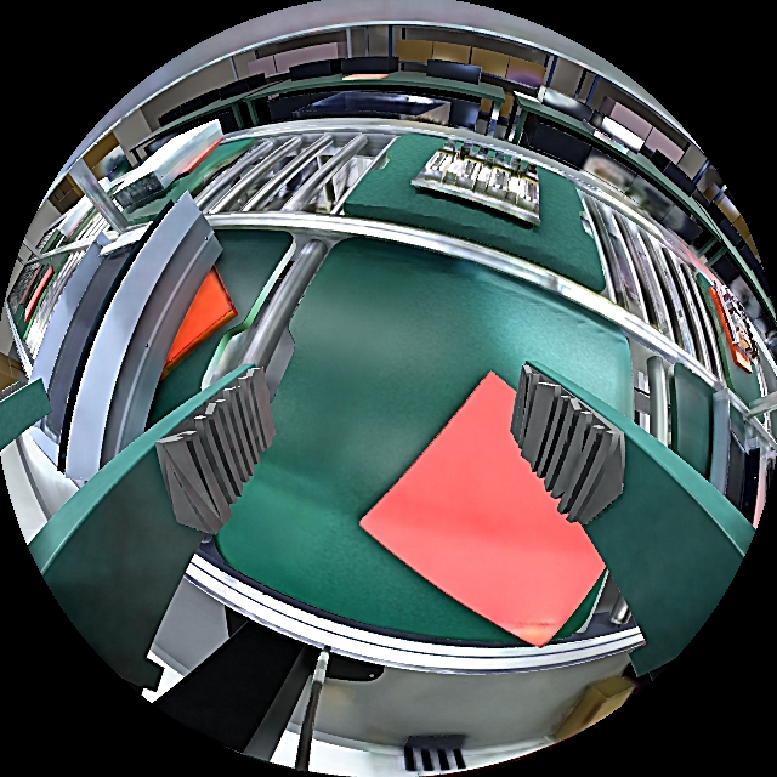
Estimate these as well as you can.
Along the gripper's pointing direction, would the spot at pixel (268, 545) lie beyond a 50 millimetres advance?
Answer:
Yes.
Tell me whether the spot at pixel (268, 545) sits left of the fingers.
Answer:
Yes.
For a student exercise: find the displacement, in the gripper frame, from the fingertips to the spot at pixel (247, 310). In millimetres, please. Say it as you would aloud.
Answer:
Left one hundred ninety-one millimetres; up eight millimetres; forward two hundred seventy-three millimetres.
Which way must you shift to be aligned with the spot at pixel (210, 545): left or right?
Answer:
Left.
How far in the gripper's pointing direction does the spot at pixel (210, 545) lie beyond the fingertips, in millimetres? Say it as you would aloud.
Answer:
One hundred four millimetres.
